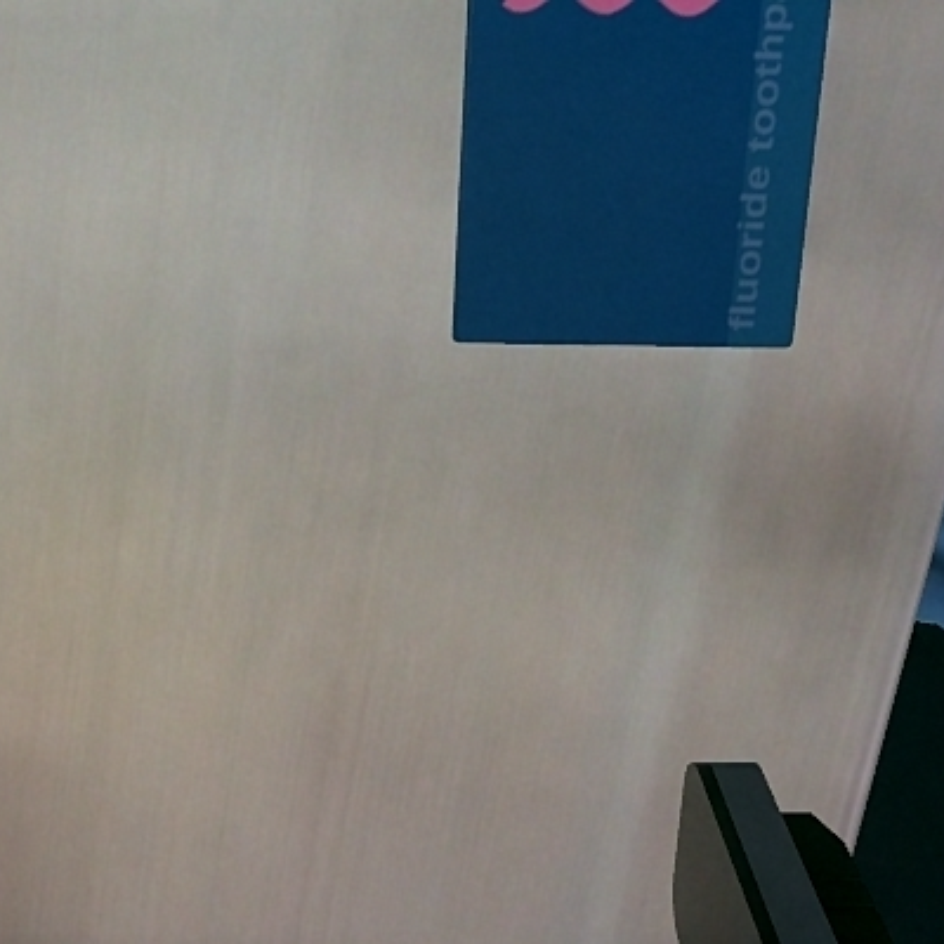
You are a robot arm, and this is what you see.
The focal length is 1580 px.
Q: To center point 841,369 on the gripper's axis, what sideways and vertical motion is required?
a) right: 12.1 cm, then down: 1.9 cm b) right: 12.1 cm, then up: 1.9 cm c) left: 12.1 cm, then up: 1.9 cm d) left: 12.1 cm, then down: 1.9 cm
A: a) right: 12.1 cm, then down: 1.9 cm
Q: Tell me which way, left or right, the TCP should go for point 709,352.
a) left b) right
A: b) right
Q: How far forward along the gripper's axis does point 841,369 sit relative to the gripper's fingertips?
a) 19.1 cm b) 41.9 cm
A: a) 19.1 cm
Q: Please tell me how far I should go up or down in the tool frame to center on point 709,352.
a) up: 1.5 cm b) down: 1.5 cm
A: b) down: 1.5 cm
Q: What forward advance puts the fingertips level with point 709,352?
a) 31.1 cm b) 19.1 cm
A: b) 19.1 cm
